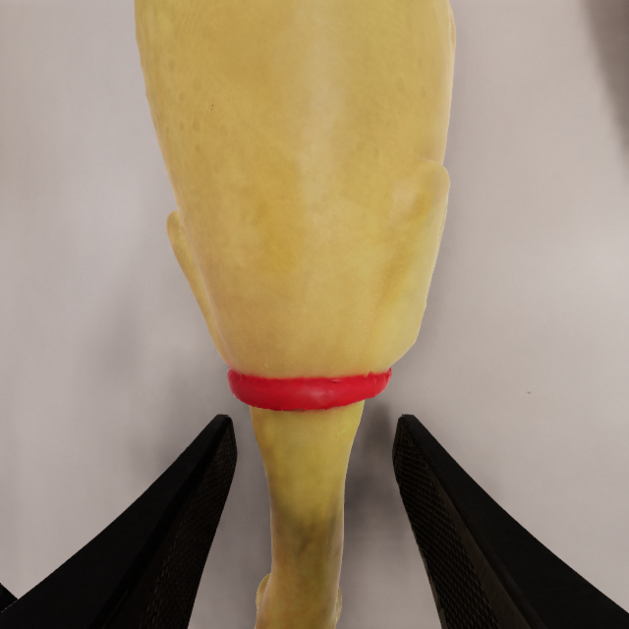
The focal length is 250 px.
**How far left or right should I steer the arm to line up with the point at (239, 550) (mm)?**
41 to the left

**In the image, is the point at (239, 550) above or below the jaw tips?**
below

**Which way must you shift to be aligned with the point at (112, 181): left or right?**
left

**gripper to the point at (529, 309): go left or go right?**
right

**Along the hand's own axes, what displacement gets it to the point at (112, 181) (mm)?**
138 to the left, then 94 up, then 125 forward

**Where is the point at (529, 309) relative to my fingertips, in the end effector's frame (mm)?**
76 to the right, then 43 up, then 15 forward

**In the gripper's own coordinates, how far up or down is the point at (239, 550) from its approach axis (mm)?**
95 down

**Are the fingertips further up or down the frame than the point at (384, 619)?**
up

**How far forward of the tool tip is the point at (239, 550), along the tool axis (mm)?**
8

